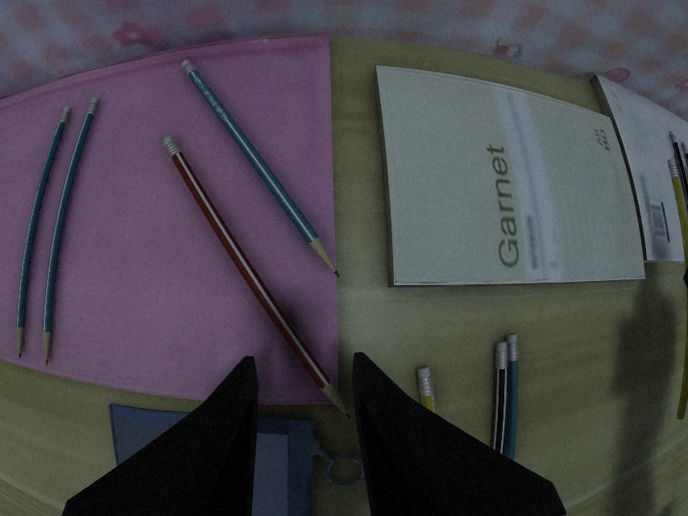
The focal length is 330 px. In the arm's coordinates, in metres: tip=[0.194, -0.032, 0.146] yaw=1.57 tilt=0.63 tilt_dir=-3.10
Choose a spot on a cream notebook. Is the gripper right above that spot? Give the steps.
Cream notebook: at (486, 211)
Going straight down, the gripper lands at: (307, 352)
Error right in the picture ≈ 0.100 m
Error up in the picture ≈ 0.067 m
Picture right, in the arm's axes = (cos(yaw), sin(yaw)) = (cos(1.57), sin(1.57)) = (0.001, 1.000)
Picture up, in the arm's axes = (-sin(yaw), cos(yaw)) = (-1.000, 0.001)
Move = error right × picture right + error up × picture up = 0.100 × (0.001, 1.000) + 0.067 × (-1.000, 0.001) = (-0.067, 0.100) m
Target = tip + move = (0.194, -0.032) + (-0.067, 0.100) = (0.127, 0.068) m
Length of the move = √((-0.067)² + 0.100²) = 0.120 m
Lined up (within 0.02 m)? 0.120 ≥ 0.02, so no
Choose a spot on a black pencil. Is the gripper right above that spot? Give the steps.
Black pencil: at (499, 369)
Going straight down, the gripper lands at: (307, 352)
Error right in the picture ≈ 0.104 m
Error up in the picture ≈ -0.020 m
Picture right, in the arm's axes = (cos(yaw), sin(yaw)) = (cos(1.57), sin(1.57)) = (0.001, 1.000)
Picture up, in the arm's axes = (-sin(yaw), cos(yaw)) = (-1.000, 0.001)
Move = error right × picture right + error up × picture up = 0.104 × (0.001, 1.000) + (-0.020) × (-1.000, 0.001) = (0.020, 0.104) m
Target = tip + move = (0.194, -0.032) + (0.020, 0.104) = (0.214, 0.072) m
Length of the move = √(0.020² + 0.104²) = 0.106 m
Lined up (within 0.02 m)? 0.106 ≥ 0.02, so no
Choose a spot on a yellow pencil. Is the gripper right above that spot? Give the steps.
Yellow pencil: at (425, 374)
Going straight down, the gripper lands at: (307, 352)
Error right in the picture ≈ 0.059 m
Error up in the picture ≈ -0.016 m
Picture right, in the arm's axes = (cos(yaw), sin(yaw)) = (cos(1.57), sin(1.57)) = (0.001, 1.000)
Picture up, in the arm's axes = (-sin(yaw), cos(yaw)) = (-1.000, 0.001)
Move = error right × picture right + error up × picture up = 0.059 × (0.001, 1.000) + (-0.016) × (-1.000, 0.001) = (0.016, 0.059) m
Target = tip + move = (0.194, -0.032) + (0.016, 0.059) = (0.210, 0.027) m
Length of the move = √(0.016² + 0.059²) = 0.061 m
Lined up (within 0.02 m)? 0.061 ≥ 0.02, so no
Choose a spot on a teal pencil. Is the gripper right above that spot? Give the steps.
Teal pencil: at (511, 344)
Going straight down, the gripper lands at: (307, 352)
Error right in the picture ≈ 0.112 m
Error up in the picture ≈ -0.007 m, after correcting for the viewing angle (in raw pixels, the point is above the landing spot)
Picture right, in the arm's axes = (cos(yaw), sin(yaw)) = (cos(1.57), sin(1.57)) = (0.001, 1.000)
Picture up, in the arm's axes = (-sin(yaw), cos(yaw)) = (-1.000, 0.001)
Move = error right × picture right + error up × picture up = 0.112 × (0.001, 1.000) + (-0.007) × (-1.000, 0.001) = (0.007, 0.112) m
Target = tip + move = (0.194, -0.032) + (0.007, 0.112) = (0.201, 0.080) m
Length of the move = √(0.007² + 0.112²) = 0.112 m
Lined up (within 0.02 m)? 0.112 ≥ 0.02, so no
